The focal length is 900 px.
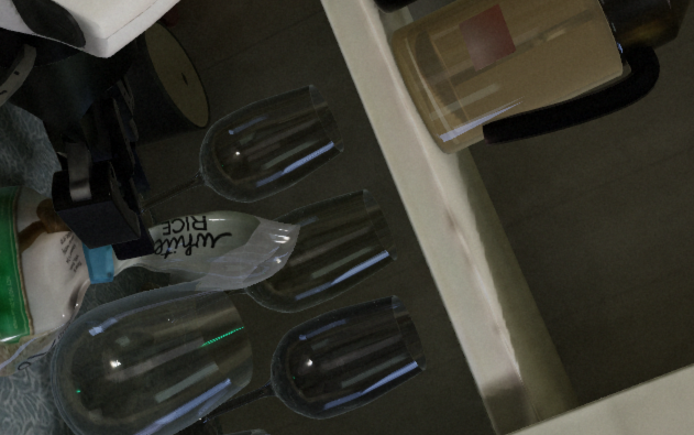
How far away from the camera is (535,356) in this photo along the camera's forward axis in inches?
19.56

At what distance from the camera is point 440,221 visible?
412 millimetres

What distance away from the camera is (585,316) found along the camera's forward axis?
691mm

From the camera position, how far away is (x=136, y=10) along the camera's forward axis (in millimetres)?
330

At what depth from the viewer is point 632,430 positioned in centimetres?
35.4

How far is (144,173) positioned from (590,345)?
363mm

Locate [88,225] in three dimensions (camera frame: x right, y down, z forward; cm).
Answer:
(-12.3, 0.4, 42.7)

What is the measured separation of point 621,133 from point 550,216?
8.4cm

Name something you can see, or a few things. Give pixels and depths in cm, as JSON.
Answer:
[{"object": "beige jug", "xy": [526, 76], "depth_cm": 44.8}, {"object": "wine glass", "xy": [173, 363], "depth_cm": 52.7}]

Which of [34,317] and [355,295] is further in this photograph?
[355,295]

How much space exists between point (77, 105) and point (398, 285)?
388 millimetres

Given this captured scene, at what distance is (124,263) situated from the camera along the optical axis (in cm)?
54.3

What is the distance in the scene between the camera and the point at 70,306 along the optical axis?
51.8 cm

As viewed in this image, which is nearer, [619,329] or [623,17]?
[623,17]

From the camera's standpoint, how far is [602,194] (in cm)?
70.2

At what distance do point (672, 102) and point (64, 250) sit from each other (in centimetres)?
46.2

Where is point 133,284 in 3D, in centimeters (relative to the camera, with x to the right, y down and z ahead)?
(-17.2, 5.4, 72.4)
